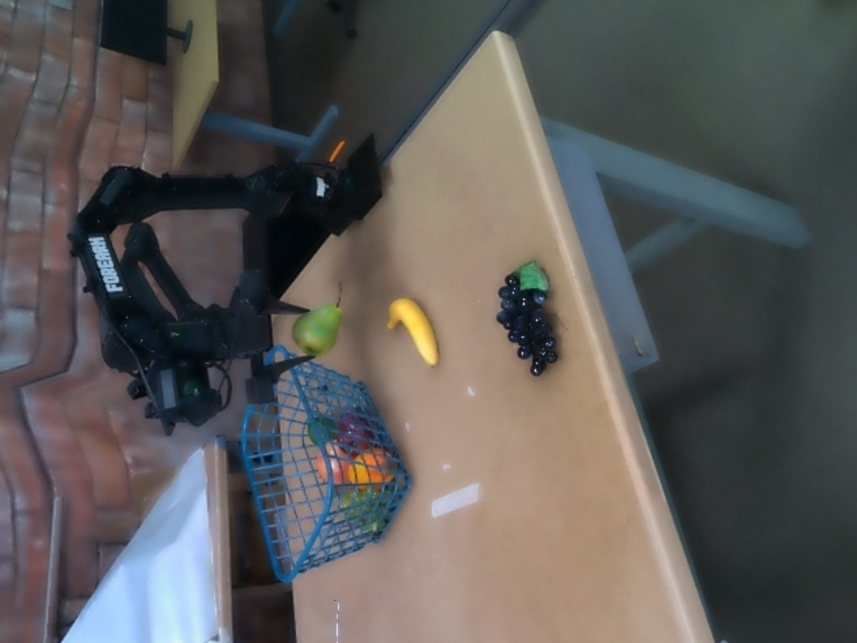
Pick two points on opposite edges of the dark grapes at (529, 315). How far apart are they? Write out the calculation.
Actual size ≈ 12.6 cm
Edges: (508, 274), (553, 363)
Size in the image = sqrt((553 - 508)^2 + (363 - 274)^2) = 100 px
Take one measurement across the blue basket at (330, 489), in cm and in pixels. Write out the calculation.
Actual size ≈ 26.2 cm
Edges: (253, 491), (388, 432)
Size in the image = sqrt((388 - 253)^2 + (491 - 432)^2) = 147 px
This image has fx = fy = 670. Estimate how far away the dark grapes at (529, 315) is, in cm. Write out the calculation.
Depth = focal length * actual size / size in the image = 670 * 12.6 / 100 = 84.4 cm
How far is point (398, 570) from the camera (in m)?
1.055
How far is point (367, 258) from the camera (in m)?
1.271
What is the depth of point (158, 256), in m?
1.622
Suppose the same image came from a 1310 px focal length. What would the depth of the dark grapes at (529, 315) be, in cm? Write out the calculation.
Depth = focal length * actual size / size in the image = 1310 * 12.6 / 100 = 165.1 cm
